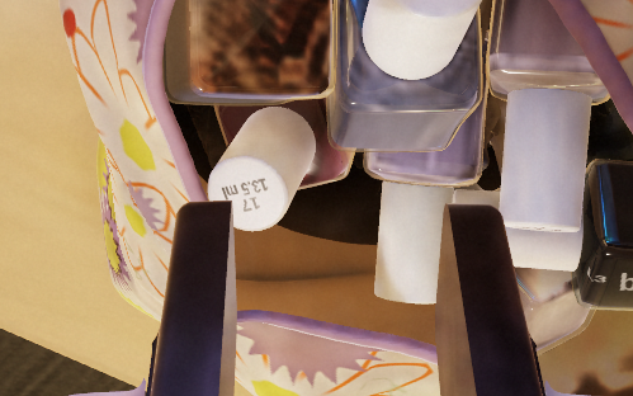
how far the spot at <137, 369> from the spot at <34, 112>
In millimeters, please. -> About 130 mm, straight-line.
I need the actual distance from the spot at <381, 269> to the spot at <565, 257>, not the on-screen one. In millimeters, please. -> Estimated: 43 mm.
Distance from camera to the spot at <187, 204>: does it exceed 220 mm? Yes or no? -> no
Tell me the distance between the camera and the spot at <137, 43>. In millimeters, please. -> Depth: 160 mm.
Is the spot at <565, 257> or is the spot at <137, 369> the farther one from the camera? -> The more distant is the spot at <137, 369>.
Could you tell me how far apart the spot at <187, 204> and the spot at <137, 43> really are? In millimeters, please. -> The distance is about 63 mm.
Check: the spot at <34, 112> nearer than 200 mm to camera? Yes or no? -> no
